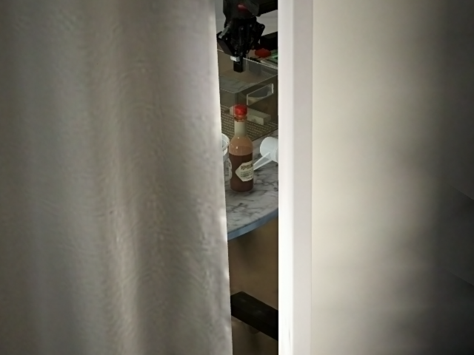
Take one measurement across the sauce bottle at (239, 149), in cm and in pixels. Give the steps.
True span ≈ 15.8 cm
Edges: (239, 115), (241, 192)
Span in the image = √((241 − 239)² + (192 − 115)²) = 77 px
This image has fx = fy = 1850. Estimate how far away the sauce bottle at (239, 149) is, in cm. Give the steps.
Distance = focal length × true span ÷ span in the image = 1850 × 15.8 ÷ 77 = 379.6 cm
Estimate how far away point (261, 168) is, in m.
3.75
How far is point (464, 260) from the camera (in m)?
2.31
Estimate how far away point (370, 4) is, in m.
2.15
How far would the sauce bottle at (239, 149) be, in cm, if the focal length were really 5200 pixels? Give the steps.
Distance = focal length × true span ÷ span in the image = 5200 × 15.8 ÷ 77 = 1067.0 cm
